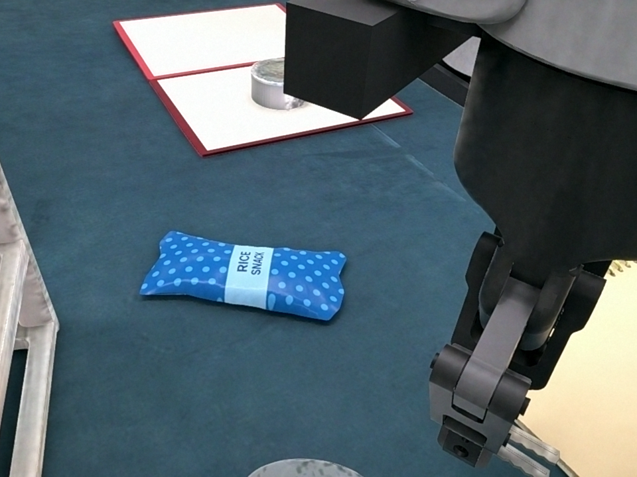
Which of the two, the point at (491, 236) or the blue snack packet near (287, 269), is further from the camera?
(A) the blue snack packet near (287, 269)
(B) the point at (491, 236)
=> A
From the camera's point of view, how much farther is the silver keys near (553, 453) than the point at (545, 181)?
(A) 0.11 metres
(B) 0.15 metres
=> A
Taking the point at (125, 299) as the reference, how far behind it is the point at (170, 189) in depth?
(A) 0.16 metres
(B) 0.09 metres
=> B
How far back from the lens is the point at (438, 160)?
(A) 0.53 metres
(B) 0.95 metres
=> A
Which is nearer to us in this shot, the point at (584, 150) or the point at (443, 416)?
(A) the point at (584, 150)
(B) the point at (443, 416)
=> A
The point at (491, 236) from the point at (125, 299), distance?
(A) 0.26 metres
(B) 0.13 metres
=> A
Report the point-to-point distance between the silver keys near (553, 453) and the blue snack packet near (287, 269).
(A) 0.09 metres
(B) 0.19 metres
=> B
